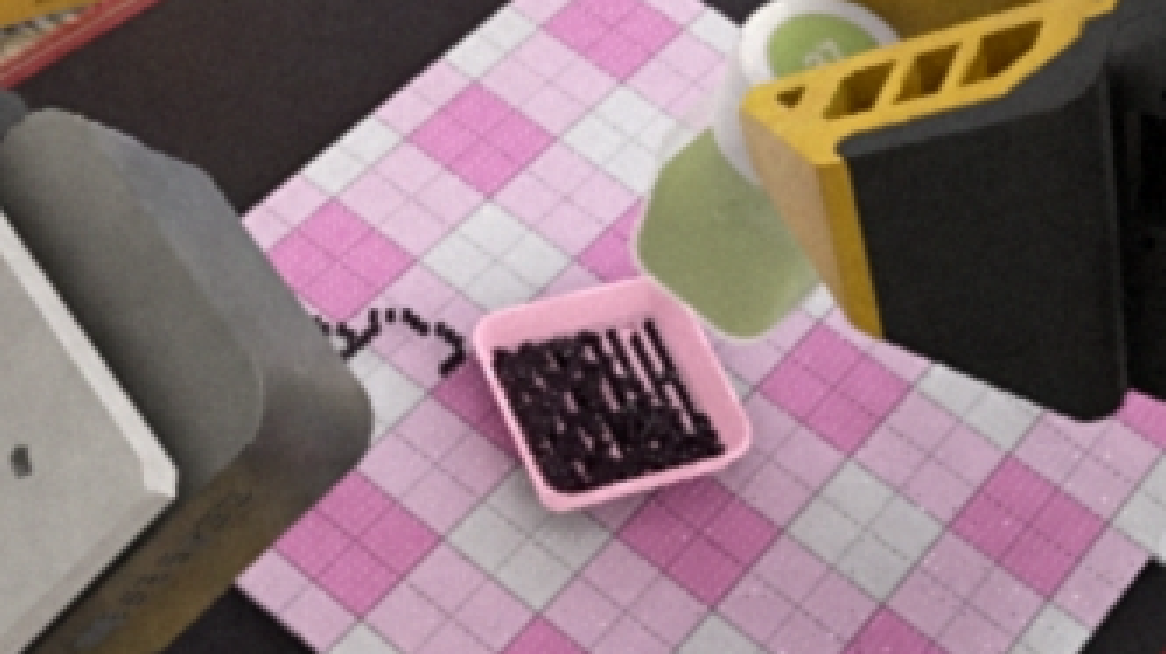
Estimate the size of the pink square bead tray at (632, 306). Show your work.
True span: about 5.0 cm
Edges: (504, 418), (717, 360)
Apparent span = sqrt((717 - 504)^2 + (418 - 360)^2) = 221 px
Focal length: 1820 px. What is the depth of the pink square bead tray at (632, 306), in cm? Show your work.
Distance from the camera = focal length * true span / apparent span = 1820 * 5.0 / 221 = 41.2 cm
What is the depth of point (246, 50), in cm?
46.5
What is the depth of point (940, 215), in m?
0.249
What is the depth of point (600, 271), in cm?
43.4
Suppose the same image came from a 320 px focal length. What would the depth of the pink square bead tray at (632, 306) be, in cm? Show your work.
Distance from the camera = focal length * true span / apparent span = 320 * 5.0 / 221 = 7.2 cm
